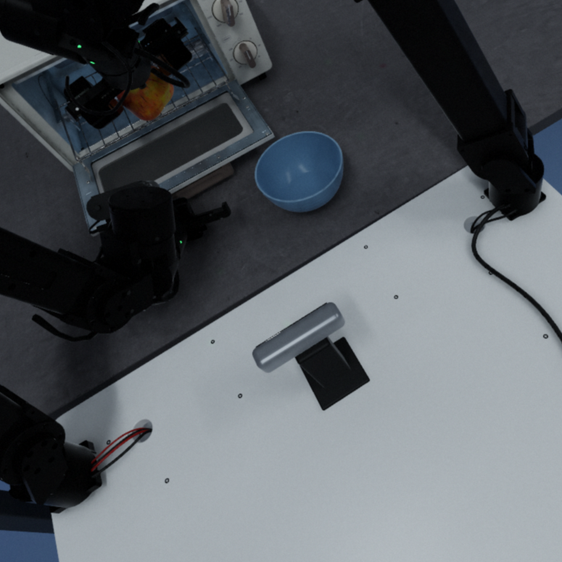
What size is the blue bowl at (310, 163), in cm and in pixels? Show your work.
Real size ~ 12.1 cm
Opposite edges: (254, 171), (343, 171)
Apparent size = 343 - 254 = 89 px
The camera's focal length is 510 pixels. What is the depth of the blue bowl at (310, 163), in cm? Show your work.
Distance = focal length * real size / apparent size = 510 * 12.1 / 89 = 69.3 cm
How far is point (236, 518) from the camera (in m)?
0.509
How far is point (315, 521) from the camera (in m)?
0.493
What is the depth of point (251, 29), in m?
0.770
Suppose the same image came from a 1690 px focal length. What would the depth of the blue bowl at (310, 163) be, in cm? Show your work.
Distance = focal length * real size / apparent size = 1690 * 12.1 / 89 = 229.8 cm
